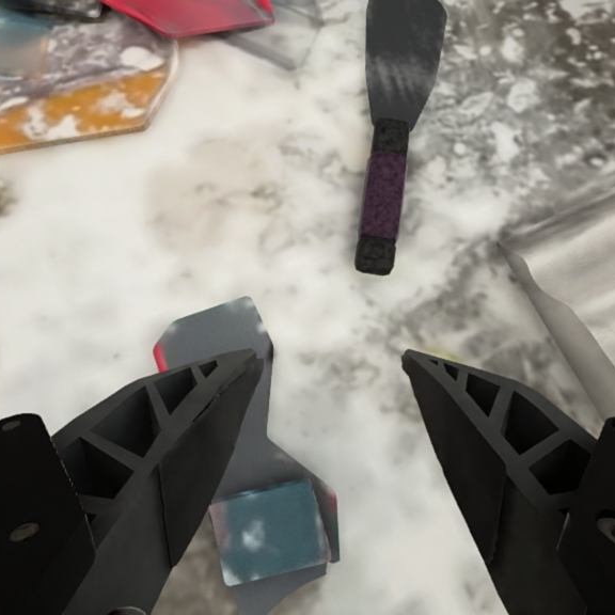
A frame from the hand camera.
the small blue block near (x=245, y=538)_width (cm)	4.0
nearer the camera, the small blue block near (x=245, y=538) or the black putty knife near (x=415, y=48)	small blue block
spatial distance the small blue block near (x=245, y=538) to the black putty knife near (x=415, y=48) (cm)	25.0
